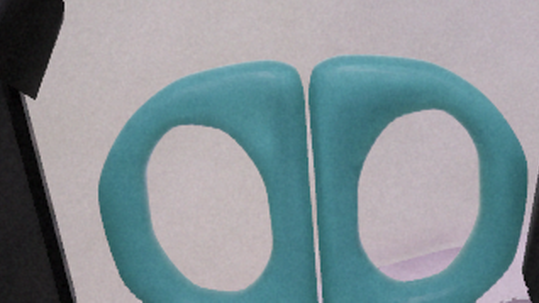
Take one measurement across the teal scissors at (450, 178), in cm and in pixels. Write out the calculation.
Real size ~ 2.7 cm
Endpoints: (315, 178), (528, 178)
Apparent size = 528 - 315 = 213 px
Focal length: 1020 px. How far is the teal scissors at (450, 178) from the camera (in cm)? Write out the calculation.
Depth = focal length * real size / apparent size = 1020 * 2.7 / 213 = 12.9 cm
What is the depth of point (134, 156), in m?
0.13
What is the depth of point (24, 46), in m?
0.10
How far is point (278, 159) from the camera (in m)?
0.13
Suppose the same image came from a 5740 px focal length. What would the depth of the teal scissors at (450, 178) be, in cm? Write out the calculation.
Depth = focal length * real size / apparent size = 5740 * 2.7 / 213 = 72.8 cm
